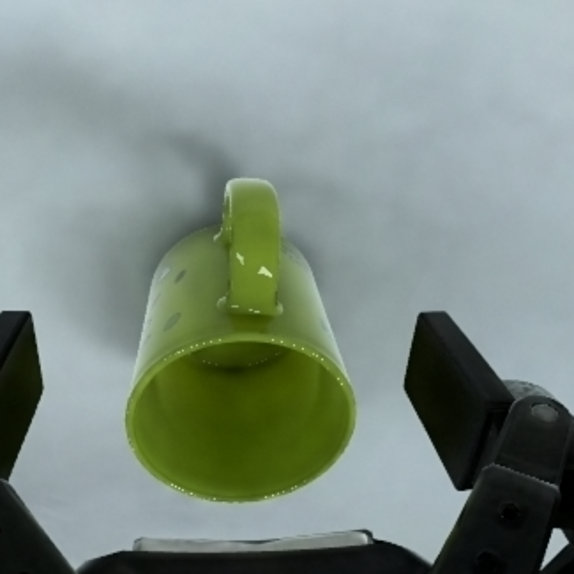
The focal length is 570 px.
[request] What depth does the camera see the green cup at pixel (x=283, y=385) at? Measure in cm. Just the number.
[reply] 27.1
[request] Find the distance between the spot at (x=115, y=4) and the camera. Measure in cm. Just the number.
[reply] 20.9
[request] Which is more close to camera, the spot at (x=308, y=324) or the spot at (x=271, y=110)?
[reply] spot at (x=308, y=324)
[request] need distance the spot at (x=87, y=83) to the green cup at pixel (x=283, y=385)
Measure in cm. Just the number.
[reply] 16.7
[request] From this vantage point, how far off is the spot at (x=309, y=209)? Measure in cm. Just the number.
[reply] 26.6
[request] How far away does the spot at (x=119, y=151) sit from the point where this was shot? Measure in cm. Just the number.
[reply] 24.1
